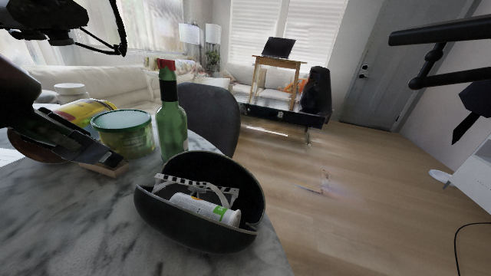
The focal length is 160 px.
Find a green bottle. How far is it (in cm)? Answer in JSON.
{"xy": [175, 139], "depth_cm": 26.2}
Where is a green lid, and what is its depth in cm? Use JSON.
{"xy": [118, 120], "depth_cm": 27.9}
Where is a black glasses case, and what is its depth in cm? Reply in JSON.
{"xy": [252, 202], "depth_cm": 21.8}
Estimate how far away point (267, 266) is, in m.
0.166
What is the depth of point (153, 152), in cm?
32.0
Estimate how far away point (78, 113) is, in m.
0.274
